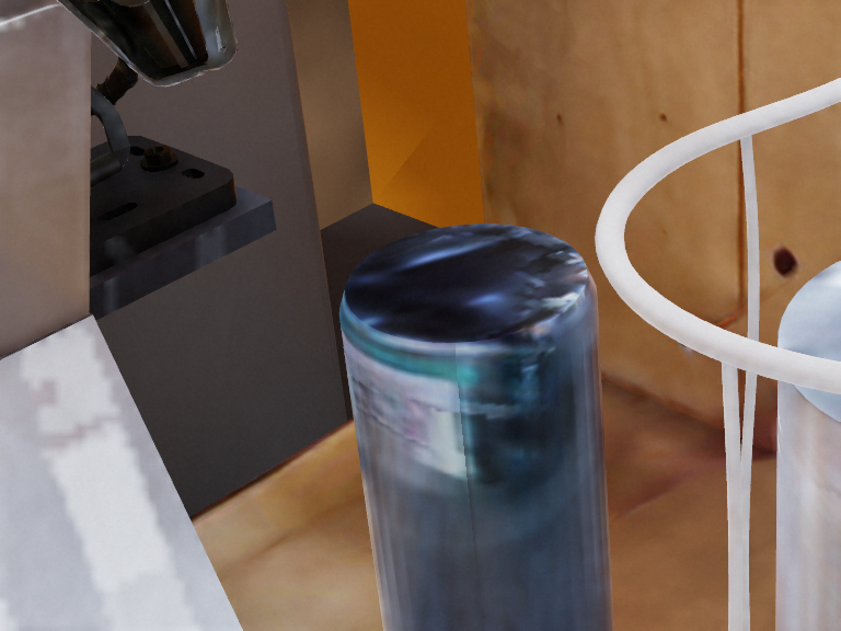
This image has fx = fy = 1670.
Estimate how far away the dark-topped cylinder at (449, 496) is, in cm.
29.7
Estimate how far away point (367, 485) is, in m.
0.30
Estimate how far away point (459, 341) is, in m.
0.27
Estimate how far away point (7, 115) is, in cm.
29.7
